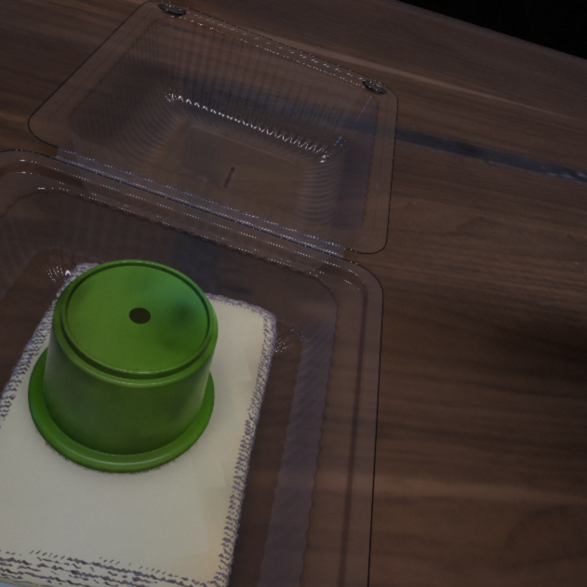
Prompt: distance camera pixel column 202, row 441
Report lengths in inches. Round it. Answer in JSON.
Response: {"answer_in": 7}

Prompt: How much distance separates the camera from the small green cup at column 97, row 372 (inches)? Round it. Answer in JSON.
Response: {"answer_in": 5}

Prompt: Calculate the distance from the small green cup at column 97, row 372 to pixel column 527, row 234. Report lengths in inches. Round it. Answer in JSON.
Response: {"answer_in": 11}

